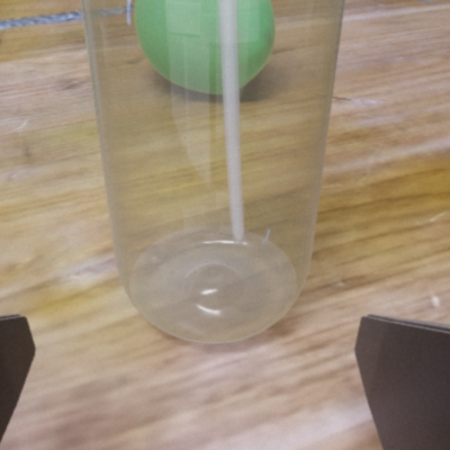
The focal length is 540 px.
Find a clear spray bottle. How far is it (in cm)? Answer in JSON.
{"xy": [215, 100], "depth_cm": 10.4}
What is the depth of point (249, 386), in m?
0.146
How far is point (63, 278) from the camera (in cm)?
17.9
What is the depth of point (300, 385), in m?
0.147
